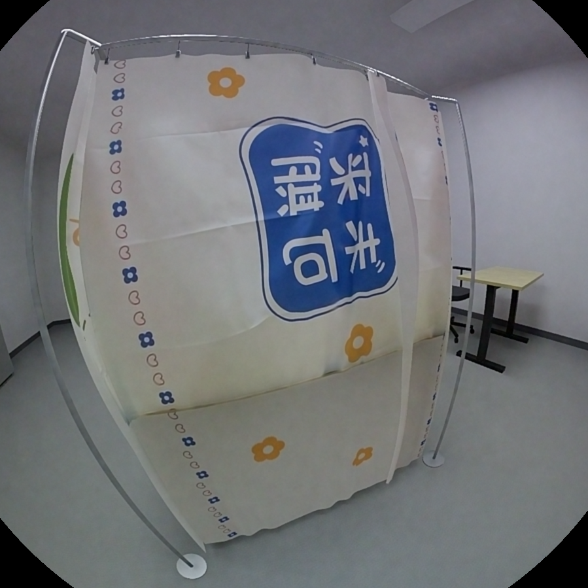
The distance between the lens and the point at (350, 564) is 0.546 metres.
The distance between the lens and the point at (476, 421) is 1.155 metres.
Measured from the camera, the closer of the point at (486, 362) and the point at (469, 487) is the point at (469, 487).
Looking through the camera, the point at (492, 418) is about 1.125 metres away.
